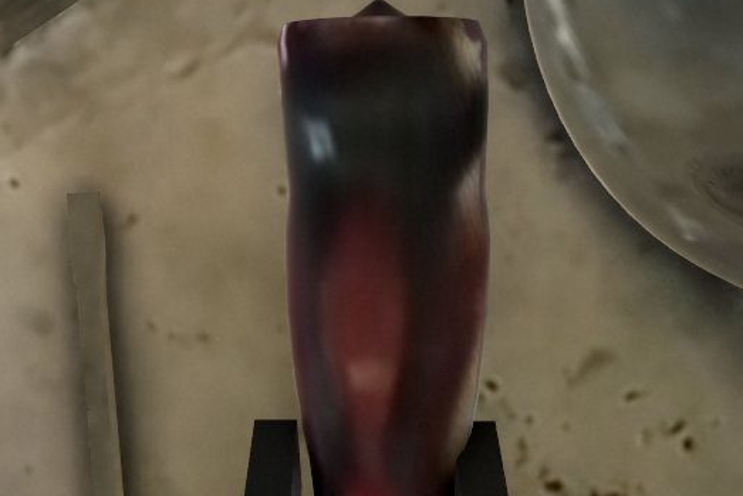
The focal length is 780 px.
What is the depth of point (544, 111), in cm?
19.7
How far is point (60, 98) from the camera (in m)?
0.194
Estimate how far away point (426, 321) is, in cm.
10.9
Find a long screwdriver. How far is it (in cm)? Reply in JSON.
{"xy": [397, 445], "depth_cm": 11.4}
